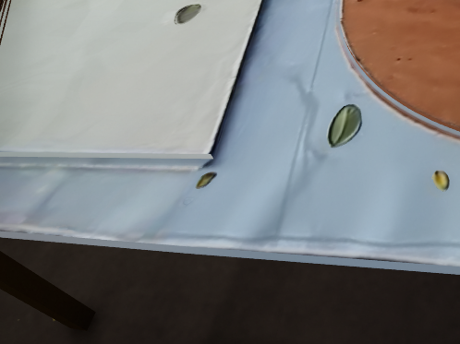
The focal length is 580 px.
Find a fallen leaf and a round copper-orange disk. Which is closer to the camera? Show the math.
Fallen leaf: pixel (346, 126), depth ≈ 66.2 cm
Round copper-orange disk: pixel (395, 26), depth ≈ 73.4 cm
Comparison: 66.2 < 73.4
Closer: fallen leaf
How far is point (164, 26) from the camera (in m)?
0.826
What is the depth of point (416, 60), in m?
0.692
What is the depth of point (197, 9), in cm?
83.2
